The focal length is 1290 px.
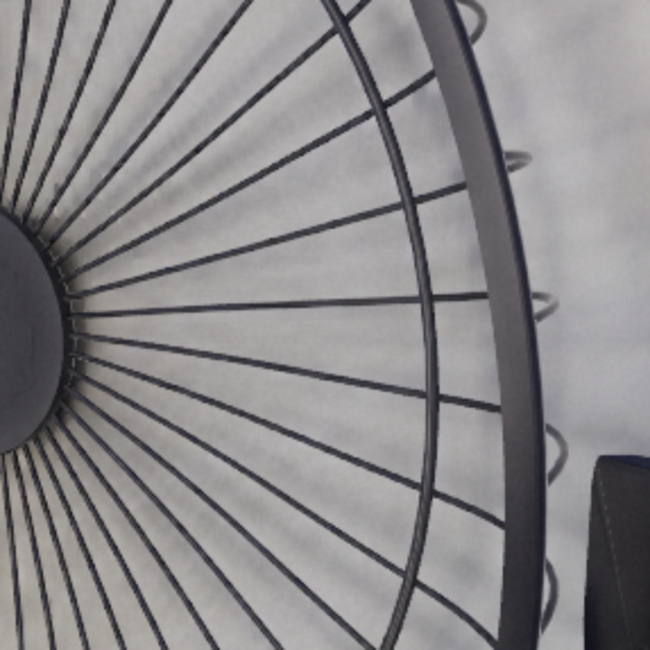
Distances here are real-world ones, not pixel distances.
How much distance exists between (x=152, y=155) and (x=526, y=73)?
2.97 inches

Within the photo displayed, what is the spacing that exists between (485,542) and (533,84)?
0.255ft

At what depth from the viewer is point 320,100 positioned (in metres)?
0.224

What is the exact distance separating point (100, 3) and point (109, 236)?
0.044 meters

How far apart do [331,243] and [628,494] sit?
0.517ft

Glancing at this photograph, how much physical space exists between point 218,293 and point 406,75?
55mm

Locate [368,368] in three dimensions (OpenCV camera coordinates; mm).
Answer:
(8, 8, 227)

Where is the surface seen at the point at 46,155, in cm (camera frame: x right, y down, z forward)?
(-5.5, -3.4, 25.5)

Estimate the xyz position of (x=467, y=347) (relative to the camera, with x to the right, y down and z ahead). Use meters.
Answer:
(0.024, 0.004, 0.217)

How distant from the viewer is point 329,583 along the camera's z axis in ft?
0.782

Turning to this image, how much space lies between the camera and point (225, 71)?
0.232 metres

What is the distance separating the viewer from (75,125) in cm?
25.1

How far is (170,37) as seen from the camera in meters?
0.237

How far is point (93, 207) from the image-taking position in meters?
0.251

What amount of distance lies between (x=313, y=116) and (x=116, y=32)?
0.149ft

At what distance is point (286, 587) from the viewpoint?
0.243 meters

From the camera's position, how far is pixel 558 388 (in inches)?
8.29

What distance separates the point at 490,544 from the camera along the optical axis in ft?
0.725
